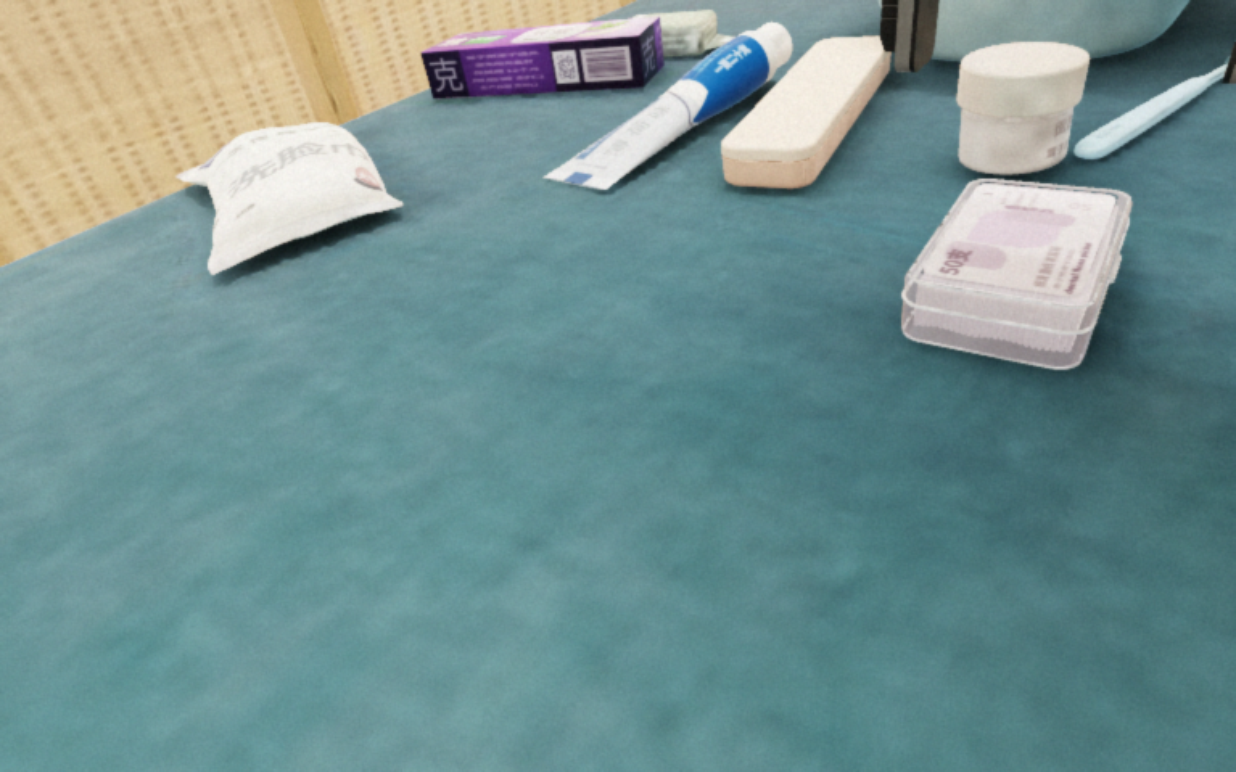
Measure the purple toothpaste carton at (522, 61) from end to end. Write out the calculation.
True size ≈ 19.6 cm
Opposite edges: (425, 70), (662, 50)
Size in the image = √((662 − 425)² + (70 − 50)²) = 238 px
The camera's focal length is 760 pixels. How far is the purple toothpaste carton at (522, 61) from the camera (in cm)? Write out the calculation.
Distance = focal length × true size / size in the image = 760 × 19.6 / 238 = 62.6 cm
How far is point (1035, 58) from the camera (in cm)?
35.1
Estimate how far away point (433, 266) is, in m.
0.384
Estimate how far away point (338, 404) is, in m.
0.298
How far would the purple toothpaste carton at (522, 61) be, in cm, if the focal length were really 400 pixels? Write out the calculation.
Distance = focal length × true size / size in the image = 400 × 19.6 / 238 = 32.9 cm
